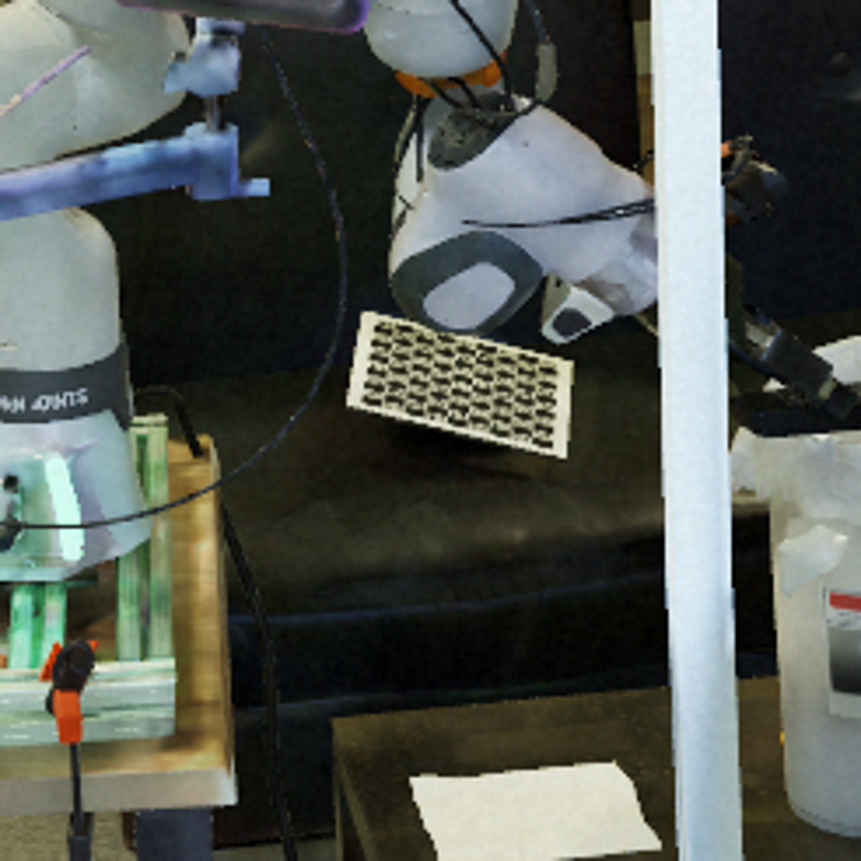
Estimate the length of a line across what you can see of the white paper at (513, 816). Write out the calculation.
Physical size: about 16.9 cm
Endpoints: (424, 824), (639, 807)
Size in pixels = sqrt((639 - 424)^2 + (824 - 807)^2) = 216 px
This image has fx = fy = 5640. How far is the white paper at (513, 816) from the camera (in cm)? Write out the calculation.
Distance from the camera = focal length * physical size / size in pixels = 5640 * 16.9 / 216 = 441.3 cm
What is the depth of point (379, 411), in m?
5.068
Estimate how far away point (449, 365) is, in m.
5.233
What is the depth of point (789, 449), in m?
4.179
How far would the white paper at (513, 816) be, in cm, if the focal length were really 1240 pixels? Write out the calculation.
Distance from the camera = focal length * physical size / size in pixels = 1240 * 16.9 / 216 = 97.0 cm
